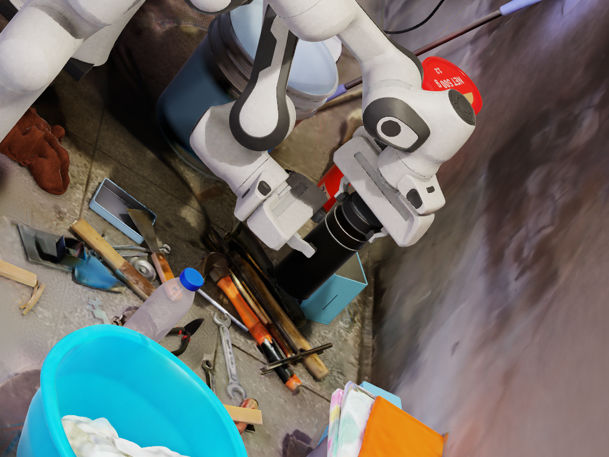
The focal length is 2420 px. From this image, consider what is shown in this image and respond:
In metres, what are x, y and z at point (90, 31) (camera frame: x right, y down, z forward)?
(-0.340, -0.314, 3.847)

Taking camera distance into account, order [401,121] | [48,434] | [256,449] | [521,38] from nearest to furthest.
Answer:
1. [48,434]
2. [401,121]
3. [256,449]
4. [521,38]

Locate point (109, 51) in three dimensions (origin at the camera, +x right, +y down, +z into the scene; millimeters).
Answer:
(-366, -332, 4531)

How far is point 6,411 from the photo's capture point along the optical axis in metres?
3.774

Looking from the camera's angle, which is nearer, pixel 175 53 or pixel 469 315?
pixel 469 315

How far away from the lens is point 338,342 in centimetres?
446.2

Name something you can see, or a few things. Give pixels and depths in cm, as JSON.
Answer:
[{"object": "dark gray bracket", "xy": [38, 250], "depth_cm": 407.8}, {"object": "clear plastic bottle", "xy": [170, 303], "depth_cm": 399.0}, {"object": "reddish-brown rag", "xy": [51, 174], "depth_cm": 419.8}]

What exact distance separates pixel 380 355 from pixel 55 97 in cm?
76.1

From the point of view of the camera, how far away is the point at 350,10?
3771mm

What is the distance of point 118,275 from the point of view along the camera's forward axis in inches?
164.66

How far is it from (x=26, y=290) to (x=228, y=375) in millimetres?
408

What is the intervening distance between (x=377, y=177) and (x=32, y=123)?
0.652 metres

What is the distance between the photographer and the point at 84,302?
160.37 inches

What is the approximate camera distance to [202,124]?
4.073 metres

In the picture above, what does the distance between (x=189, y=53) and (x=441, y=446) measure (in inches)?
45.31

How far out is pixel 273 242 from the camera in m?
4.027

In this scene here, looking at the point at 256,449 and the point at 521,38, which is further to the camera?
the point at 521,38

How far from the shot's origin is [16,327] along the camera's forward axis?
12.866 feet
